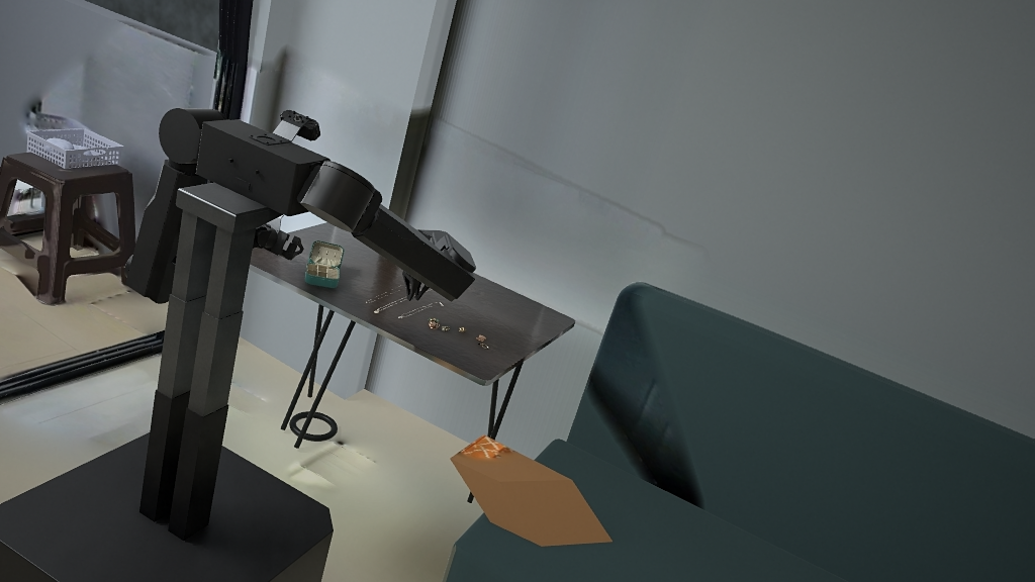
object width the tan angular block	0.20 m
